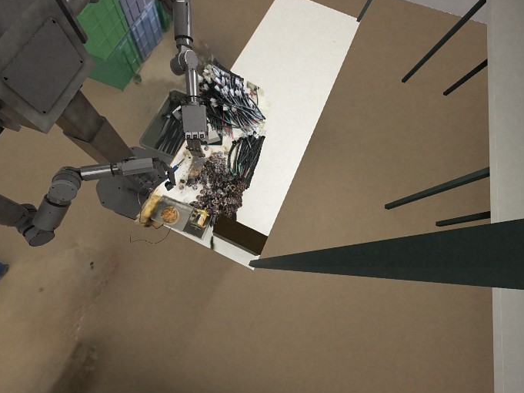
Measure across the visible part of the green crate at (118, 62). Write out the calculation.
Physical size ≈ 55.9 cm
Edge pixels: (94, 80), (139, 52)
Size in pixels = √((139 − 94)² + (80 − 52)²) = 53 px
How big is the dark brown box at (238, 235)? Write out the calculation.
Physical size ≈ 21.9 cm
Edge pixels: (216, 224), (263, 247)
Size in pixels = √((263 − 216)² + (247 − 224)²) = 52 px
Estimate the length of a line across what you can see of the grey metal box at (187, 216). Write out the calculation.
Physical size ≈ 23.9 cm
Edge pixels: (157, 205), (209, 225)
Size in pixels = √((209 − 157)² + (225 − 205)²) = 56 px
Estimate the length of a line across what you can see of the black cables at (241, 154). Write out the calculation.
Physical size ≈ 15.9 cm
Edge pixels: (229, 151), (259, 159)
Size in pixels = √((259 − 229)² + (159 − 151)²) = 31 px
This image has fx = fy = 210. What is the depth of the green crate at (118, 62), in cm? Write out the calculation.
Depth = focal length × physical size / size in pixels = 210 × 55.9 / 53 = 221.5 cm
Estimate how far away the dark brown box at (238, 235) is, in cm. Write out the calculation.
Depth = focal length × physical size / size in pixels = 210 × 21.9 / 52 = 88.4 cm
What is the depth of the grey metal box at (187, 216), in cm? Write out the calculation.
Depth = focal length × physical size / size in pixels = 210 × 23.9 / 56 = 89.6 cm
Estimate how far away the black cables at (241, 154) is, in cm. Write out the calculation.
Depth = focal length × physical size / size in pixels = 210 × 15.9 / 31 = 107.7 cm
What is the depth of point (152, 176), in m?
1.520
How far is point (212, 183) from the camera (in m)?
1.045
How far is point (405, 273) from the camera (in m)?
0.153
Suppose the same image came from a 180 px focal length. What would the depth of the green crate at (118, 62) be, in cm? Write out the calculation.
Depth = focal length × physical size / size in pixels = 180 × 55.9 / 53 = 189.8 cm
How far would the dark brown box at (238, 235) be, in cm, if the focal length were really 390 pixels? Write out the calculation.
Depth = focal length × physical size / size in pixels = 390 × 21.9 / 52 = 164.2 cm
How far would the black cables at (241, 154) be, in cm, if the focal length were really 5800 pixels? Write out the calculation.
Depth = focal length × physical size / size in pixels = 5800 × 15.9 / 31 = 2974.8 cm
